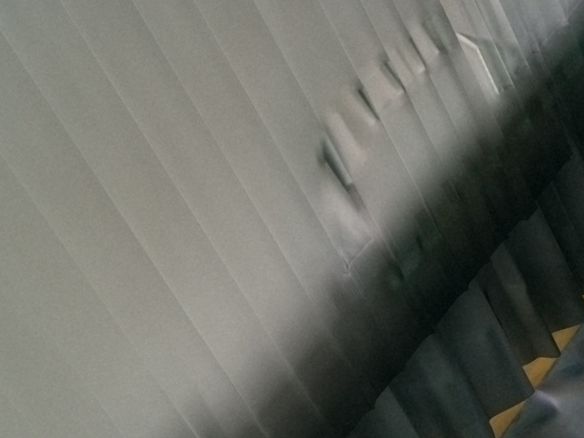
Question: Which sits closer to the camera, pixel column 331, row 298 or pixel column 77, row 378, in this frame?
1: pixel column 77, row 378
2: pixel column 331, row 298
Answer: 1

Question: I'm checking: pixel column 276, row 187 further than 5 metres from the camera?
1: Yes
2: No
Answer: 2

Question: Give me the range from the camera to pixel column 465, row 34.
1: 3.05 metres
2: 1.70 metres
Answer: 1

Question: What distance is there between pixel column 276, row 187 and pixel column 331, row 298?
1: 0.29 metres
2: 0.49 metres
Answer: 1

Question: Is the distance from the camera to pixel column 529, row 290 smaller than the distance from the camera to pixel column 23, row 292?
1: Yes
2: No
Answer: 2

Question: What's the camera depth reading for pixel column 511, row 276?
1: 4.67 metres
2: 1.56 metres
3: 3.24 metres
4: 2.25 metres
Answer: 3

